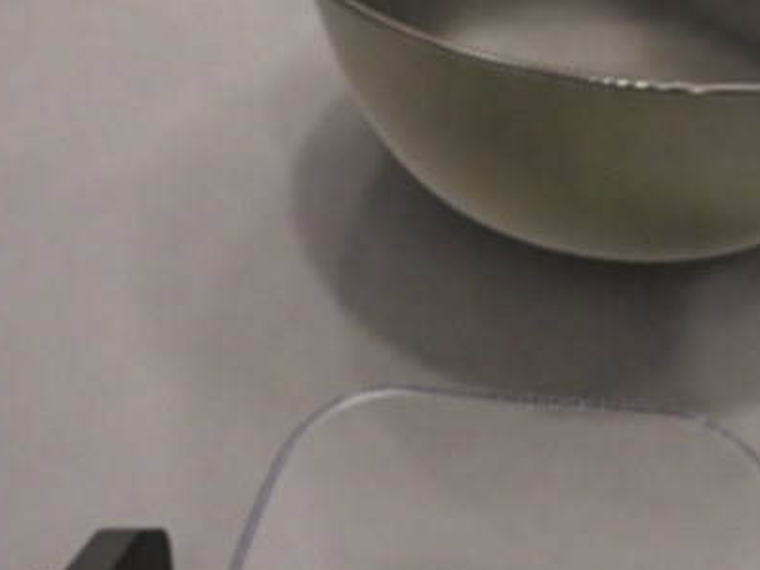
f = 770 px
(1) Robot, how far forward along the gripper's axis is the silver metal container at (578, 101) from your fingertips? Round it. Don't use digits.
Solution: Three inches.
(2) Robot, how far forward along the gripper's axis is the spot at pixel (334, 387) from your fingertips? Round it. Don't use digits.
Solution: Four inches.
(3) Robot, how far forward along the gripper's axis is the spot at pixel (591, 109) from your fingertips? Round it. Don't use digits.
Solution: Three inches.
(4) Robot, how far forward along the gripper's axis is the spot at pixel (250, 338) from your fingertips? Round it. Don't use digits.
Solution: Five inches.
(5) How far vertically does the silver metal container at (578, 101) sit from the gripper's forward line, in the gripper's own frame? Round it. Don't use digits.
Solution: Up two inches.
(6) Does the clear plastic container at (738, 565) lie left or right of the jaws?
Solution: Right.
(7) By how much, and which way, is the spot at pixel (250, 338) off to the side of the gripper? Round it. Don't use digits.
Solution: Left three inches.
